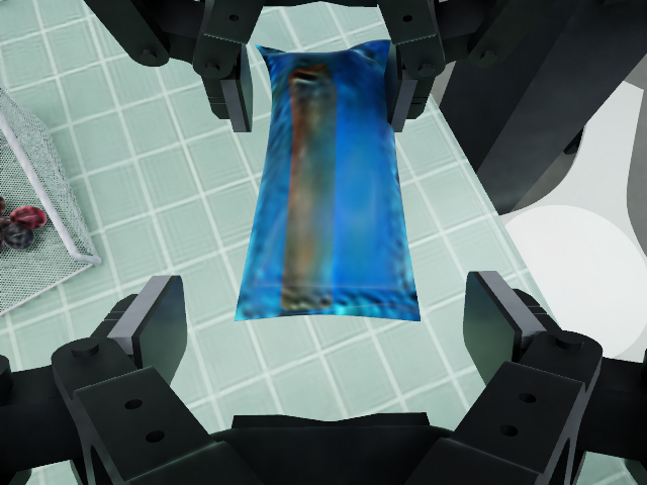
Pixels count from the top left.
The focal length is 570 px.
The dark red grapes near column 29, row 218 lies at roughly 39.6 cm from the camera.
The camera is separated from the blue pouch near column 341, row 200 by 19.4 cm.
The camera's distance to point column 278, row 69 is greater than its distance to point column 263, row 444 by 13.7 cm.
